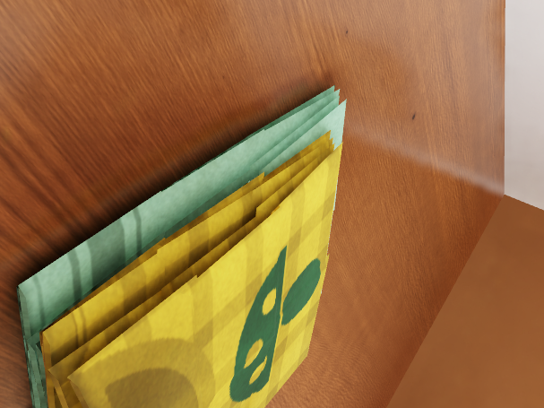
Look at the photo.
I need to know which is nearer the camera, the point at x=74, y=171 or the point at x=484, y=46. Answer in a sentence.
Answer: When the point at x=74, y=171 and the point at x=484, y=46 are compared by distance to the camera, the closer is the point at x=74, y=171.
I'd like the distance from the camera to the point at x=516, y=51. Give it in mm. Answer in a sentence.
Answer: In this image, the depth of the point at x=516, y=51 is roughly 761 mm.
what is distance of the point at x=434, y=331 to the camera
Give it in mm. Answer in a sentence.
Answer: The distance between the camera and the point at x=434, y=331 comes out to 973 mm.
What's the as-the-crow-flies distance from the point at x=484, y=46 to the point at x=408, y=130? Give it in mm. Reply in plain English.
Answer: Straight-line distance, the point at x=484, y=46 to the point at x=408, y=130: 139 mm.
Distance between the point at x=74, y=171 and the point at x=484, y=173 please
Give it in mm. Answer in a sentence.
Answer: The vector from the point at x=74, y=171 to the point at x=484, y=173 has a length of 654 mm.
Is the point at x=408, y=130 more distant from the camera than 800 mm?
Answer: No.
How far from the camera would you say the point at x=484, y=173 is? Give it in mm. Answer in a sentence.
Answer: In this image, the depth of the point at x=484, y=173 is roughly 895 mm.
